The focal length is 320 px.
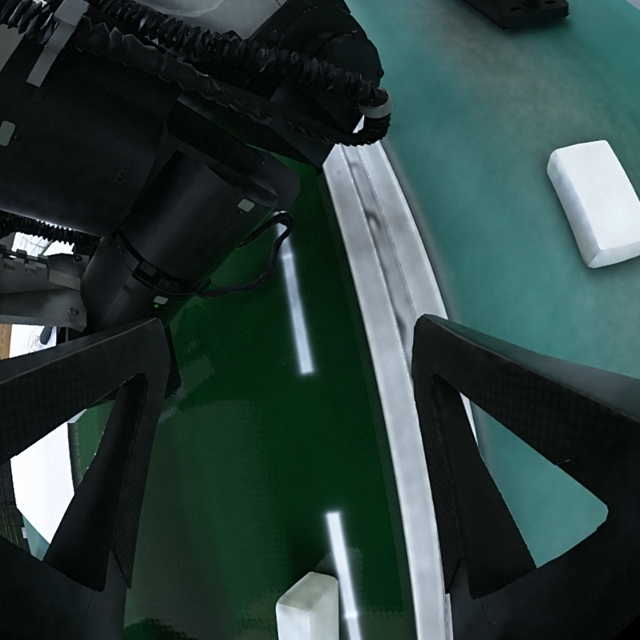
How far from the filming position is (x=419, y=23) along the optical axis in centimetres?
17.6

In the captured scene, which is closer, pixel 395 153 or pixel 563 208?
pixel 563 208

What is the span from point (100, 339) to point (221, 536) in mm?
193

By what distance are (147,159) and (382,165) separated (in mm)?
132

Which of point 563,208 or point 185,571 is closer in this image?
point 563,208

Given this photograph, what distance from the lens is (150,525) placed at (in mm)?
207

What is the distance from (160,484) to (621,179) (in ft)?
1.124

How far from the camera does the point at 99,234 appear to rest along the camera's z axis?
0.094 meters

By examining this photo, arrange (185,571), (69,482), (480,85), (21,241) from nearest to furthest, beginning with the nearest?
(480,85) → (185,571) → (69,482) → (21,241)

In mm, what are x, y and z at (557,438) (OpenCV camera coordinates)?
(28, 14, 29)

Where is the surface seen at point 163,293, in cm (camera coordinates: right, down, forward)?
(-6.9, -1.1, 13.1)

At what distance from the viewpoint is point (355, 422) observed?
15.7 cm

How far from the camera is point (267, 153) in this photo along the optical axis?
0.425 feet

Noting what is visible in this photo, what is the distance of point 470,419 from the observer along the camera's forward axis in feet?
0.424

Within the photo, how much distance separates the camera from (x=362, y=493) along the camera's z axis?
14.8 centimetres

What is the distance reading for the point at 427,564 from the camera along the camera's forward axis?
0.121 metres

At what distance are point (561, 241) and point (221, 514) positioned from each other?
24.8cm
